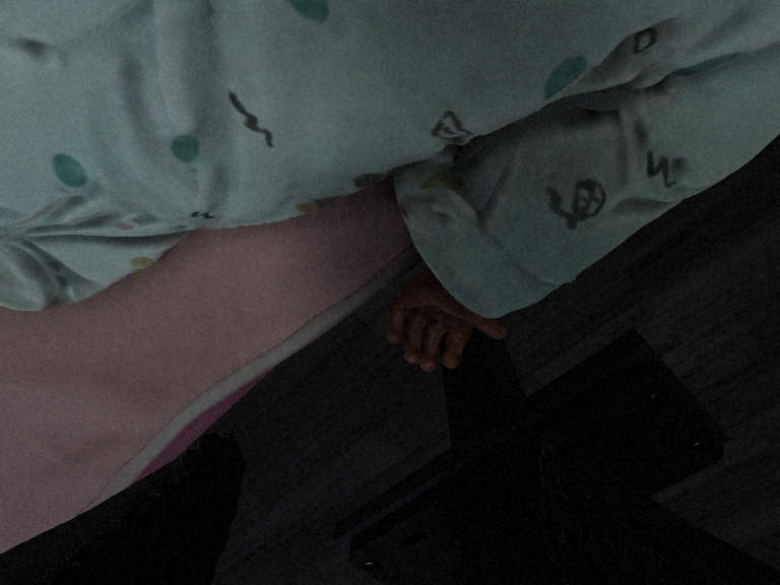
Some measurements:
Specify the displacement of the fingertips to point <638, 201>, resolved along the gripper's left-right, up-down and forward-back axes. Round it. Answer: Right: 7 centimeters, up: 5 centimeters and forward: 4 centimeters
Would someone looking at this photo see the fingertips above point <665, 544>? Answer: Yes
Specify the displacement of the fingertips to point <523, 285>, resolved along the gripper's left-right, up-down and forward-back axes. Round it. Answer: Right: 4 centimeters, up: 3 centimeters and forward: 4 centimeters
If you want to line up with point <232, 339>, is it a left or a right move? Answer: Left
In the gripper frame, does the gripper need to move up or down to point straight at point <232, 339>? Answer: Down
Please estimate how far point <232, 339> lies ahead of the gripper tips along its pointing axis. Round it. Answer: 9 centimeters
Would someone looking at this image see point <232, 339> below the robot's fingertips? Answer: No
